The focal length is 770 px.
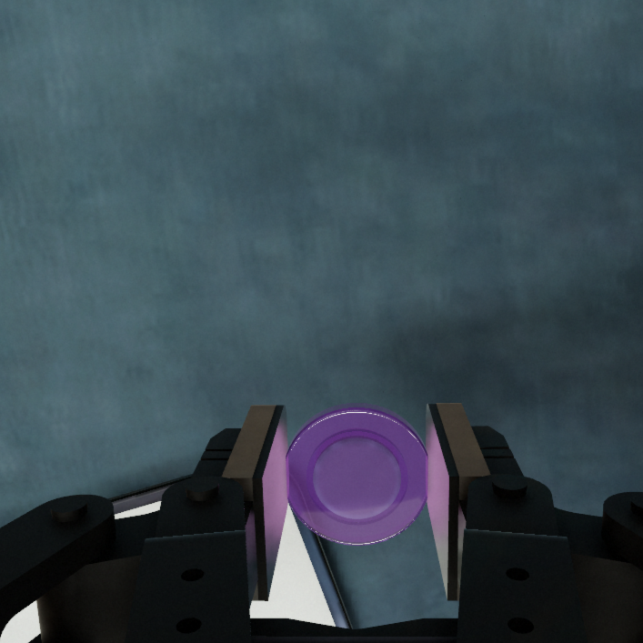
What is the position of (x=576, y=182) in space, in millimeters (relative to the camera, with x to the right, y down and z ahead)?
(65, -36, 196)

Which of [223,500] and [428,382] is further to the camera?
[428,382]

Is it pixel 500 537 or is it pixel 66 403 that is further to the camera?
pixel 66 403

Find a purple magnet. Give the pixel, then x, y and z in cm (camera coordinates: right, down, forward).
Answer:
(328, 471), at (0.1, 3.0, 15.5)

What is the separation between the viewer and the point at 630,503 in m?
0.106

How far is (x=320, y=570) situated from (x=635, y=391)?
0.102 meters

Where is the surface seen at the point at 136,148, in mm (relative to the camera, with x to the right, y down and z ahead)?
(-48, -45, 202)

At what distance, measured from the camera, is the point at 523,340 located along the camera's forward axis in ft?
0.678

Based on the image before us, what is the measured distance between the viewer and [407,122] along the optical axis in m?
0.195

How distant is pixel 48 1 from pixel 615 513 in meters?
0.177

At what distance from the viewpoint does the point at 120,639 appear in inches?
4.32

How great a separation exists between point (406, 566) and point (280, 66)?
0.144 metres

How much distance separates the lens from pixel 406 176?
0.198 m

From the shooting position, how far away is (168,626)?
0.076 meters

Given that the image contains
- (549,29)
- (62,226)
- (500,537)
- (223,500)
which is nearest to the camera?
(500,537)

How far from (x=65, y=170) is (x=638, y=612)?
170 mm

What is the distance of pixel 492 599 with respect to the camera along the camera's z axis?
78 mm

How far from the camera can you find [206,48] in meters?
0.194
